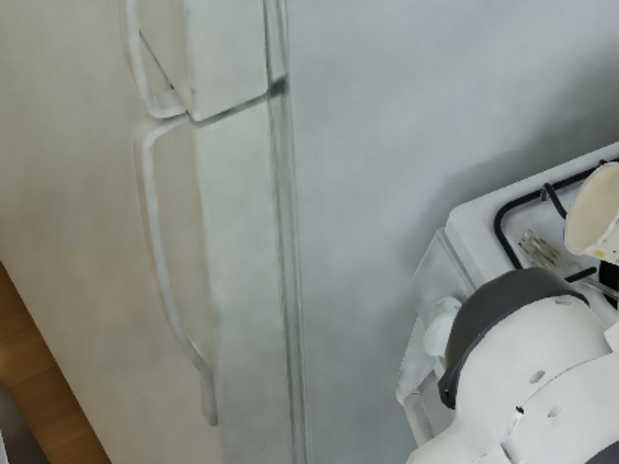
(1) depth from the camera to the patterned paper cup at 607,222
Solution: Approx. 340 cm.
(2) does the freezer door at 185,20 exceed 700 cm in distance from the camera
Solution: No.
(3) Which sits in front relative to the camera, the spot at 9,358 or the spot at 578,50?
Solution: The spot at 578,50.
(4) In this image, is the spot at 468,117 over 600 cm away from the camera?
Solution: No.
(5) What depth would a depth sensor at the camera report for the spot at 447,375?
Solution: Approx. 264 cm.
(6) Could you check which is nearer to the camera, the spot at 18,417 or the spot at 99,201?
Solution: The spot at 99,201.
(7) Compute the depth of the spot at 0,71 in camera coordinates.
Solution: Approx. 401 cm.
